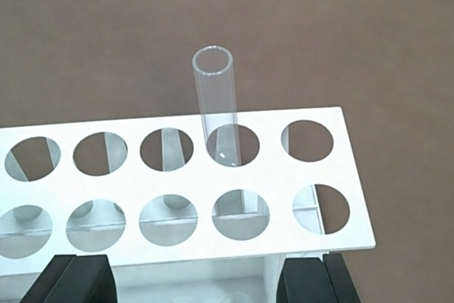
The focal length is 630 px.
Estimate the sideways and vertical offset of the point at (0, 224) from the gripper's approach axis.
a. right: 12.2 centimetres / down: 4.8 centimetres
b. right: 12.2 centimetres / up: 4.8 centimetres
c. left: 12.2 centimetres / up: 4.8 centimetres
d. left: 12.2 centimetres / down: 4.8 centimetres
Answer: d
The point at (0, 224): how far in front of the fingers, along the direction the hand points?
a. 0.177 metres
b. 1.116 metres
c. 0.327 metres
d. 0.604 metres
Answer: a
